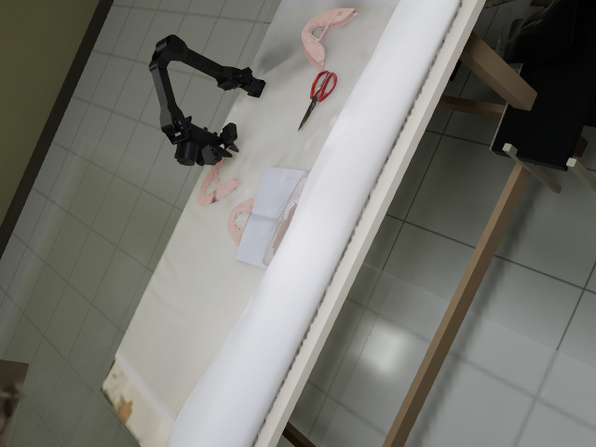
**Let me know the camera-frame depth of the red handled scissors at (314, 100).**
2.07 meters

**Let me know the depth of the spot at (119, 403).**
2.31 meters

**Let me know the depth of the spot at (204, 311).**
2.13 meters

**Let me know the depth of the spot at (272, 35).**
2.38 meters

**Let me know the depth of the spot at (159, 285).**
2.37 meters

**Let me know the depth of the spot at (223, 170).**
2.32 meters

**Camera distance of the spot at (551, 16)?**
1.97 meters

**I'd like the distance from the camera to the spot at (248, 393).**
1.70 meters

